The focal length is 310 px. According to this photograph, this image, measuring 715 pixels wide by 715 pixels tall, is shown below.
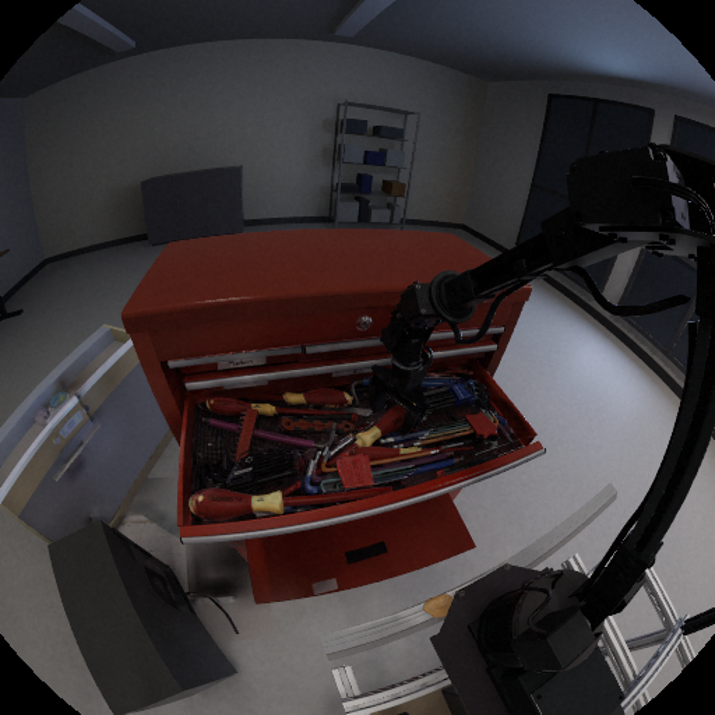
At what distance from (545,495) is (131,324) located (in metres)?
1.612

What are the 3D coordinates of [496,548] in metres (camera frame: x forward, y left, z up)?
(0.999, -0.557, -0.764)

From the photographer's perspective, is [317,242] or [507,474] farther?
[507,474]

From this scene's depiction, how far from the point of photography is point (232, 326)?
0.339 m

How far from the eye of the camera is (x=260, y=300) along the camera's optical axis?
330 millimetres

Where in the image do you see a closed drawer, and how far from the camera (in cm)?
[292, 370], 40.3 cm

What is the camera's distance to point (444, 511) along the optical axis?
646mm

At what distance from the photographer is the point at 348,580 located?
51.0 centimetres

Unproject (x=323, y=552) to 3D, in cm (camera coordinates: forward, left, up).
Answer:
(55.3, 7.1, -40.2)

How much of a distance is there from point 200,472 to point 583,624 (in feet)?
1.400

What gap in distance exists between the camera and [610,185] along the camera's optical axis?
0.075 m

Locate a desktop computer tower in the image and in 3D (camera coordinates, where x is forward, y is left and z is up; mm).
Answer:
[108,573], at (411, 554, -479)

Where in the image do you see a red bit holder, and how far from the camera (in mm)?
(249, 426), 408 mm

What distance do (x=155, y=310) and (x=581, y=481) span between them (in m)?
1.821

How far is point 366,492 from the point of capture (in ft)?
1.124

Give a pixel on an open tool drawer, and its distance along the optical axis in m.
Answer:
(355, 509), 0.322 m

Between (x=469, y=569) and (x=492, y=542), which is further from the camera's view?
(x=492, y=542)

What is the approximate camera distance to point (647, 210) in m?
0.065

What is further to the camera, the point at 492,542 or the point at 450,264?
the point at 492,542

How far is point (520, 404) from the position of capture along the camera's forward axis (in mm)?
1667

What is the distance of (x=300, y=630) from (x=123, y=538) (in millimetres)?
622
